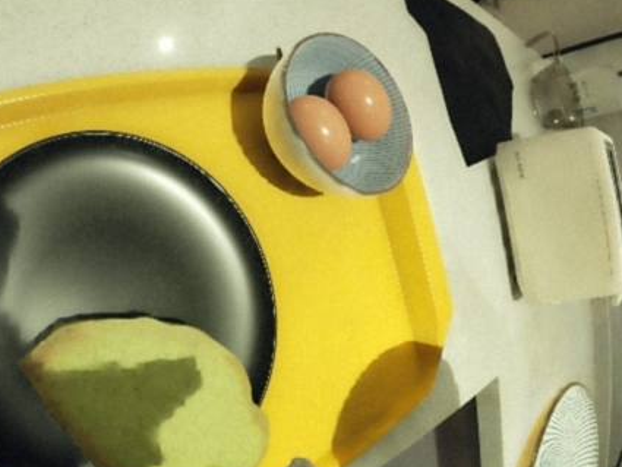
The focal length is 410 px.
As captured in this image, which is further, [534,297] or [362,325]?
[534,297]

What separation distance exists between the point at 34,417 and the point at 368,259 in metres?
0.266

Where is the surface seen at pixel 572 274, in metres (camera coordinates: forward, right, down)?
(0.437, 0.325, 0.045)

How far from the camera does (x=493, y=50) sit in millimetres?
619

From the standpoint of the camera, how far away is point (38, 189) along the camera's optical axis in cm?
17.9

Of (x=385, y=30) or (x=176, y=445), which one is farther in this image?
(x=385, y=30)

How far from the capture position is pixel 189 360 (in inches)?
7.74

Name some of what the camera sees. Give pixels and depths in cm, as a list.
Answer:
- green bread slice (207, 420): 19.0 cm
- glass jug (555, 100): 63.8 cm
- toaster (559, 195): 44.0 cm

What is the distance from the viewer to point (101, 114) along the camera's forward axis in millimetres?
216

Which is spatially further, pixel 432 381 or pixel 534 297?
pixel 534 297

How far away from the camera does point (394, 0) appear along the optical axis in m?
0.440

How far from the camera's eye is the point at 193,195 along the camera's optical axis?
0.234m

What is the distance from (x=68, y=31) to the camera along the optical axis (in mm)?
207

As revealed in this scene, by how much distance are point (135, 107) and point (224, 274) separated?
117mm

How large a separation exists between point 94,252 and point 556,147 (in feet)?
1.609

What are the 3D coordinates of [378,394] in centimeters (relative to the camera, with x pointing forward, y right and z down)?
(32.1, 5.5, 13.4)

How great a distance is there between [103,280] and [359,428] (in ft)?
0.734

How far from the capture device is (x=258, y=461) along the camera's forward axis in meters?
0.197
